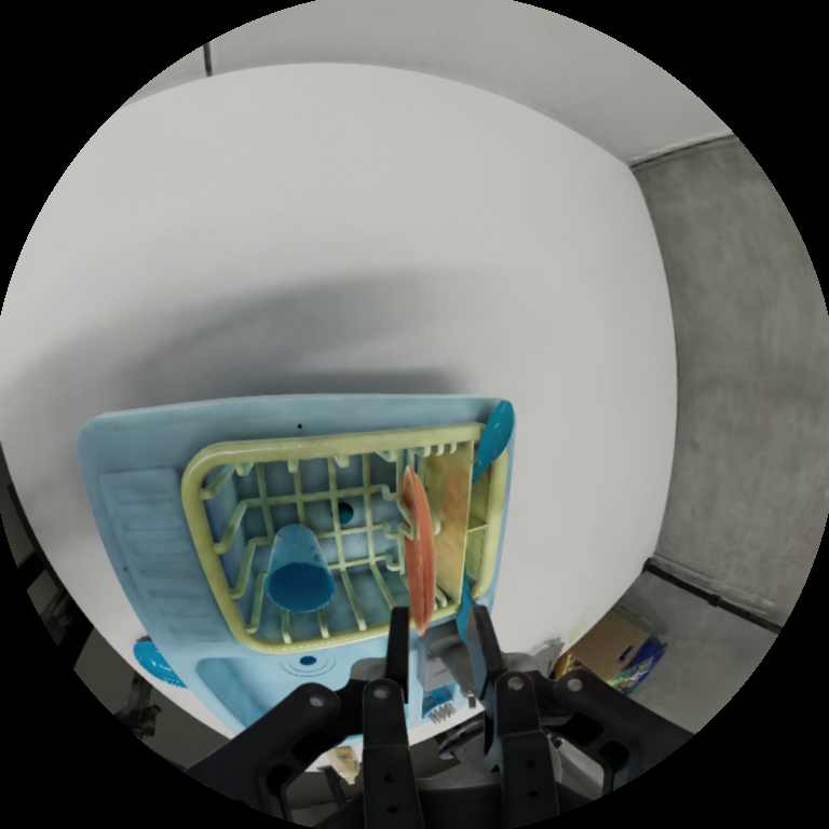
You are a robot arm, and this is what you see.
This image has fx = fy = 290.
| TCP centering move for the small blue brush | Right: 16 millimeters; down: 231 millimeters. |
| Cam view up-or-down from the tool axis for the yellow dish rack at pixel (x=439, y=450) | Up. |
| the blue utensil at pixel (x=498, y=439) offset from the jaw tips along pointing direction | 68 millimeters. |
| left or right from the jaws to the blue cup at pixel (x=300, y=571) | Left. |
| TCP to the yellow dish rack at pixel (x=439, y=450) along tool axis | 60 millimeters. |
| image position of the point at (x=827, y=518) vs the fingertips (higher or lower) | Higher. |
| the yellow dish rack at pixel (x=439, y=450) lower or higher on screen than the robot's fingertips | Higher. |
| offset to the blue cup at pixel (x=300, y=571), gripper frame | Left: 89 millimeters; down: 31 millimeters; forward: 67 millimeters. |
